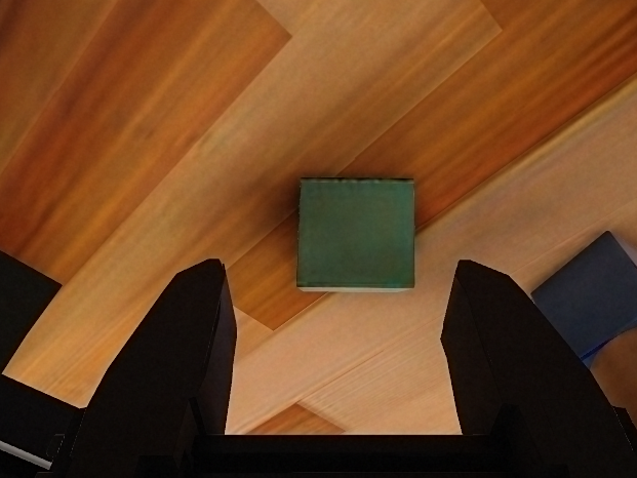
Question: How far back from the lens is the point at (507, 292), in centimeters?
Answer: 10.0 centimeters or so.

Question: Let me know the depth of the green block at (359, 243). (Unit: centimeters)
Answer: I'd estimate 12.2 centimeters.

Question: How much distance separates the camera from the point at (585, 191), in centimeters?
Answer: Estimated at 12.6 centimeters.

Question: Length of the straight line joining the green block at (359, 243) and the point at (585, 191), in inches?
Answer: Just about 2.4 inches.

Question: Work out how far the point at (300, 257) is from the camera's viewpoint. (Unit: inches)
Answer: The depth is 4.8 inches.

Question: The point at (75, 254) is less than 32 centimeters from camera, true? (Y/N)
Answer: Y

